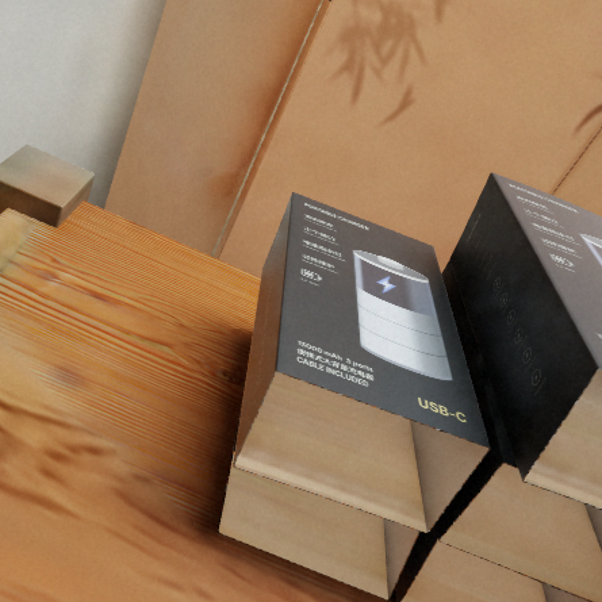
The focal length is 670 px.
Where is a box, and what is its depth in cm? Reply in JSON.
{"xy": [315, 376], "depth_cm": 28.8}
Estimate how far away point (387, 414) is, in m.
0.384
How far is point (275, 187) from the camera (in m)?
1.052
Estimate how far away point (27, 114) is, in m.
1.434
